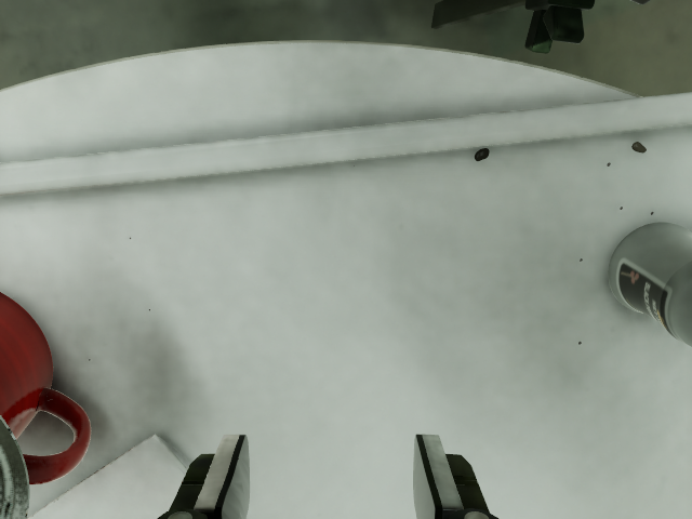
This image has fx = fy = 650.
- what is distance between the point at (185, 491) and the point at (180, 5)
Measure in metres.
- 0.909 metres
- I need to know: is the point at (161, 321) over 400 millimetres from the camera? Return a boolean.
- False
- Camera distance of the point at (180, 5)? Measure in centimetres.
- 93.4 centimetres
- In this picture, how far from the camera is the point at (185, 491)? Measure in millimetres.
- 156 millimetres
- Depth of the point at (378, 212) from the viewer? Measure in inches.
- 11.3 inches
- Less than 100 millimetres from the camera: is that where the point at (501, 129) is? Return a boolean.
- False
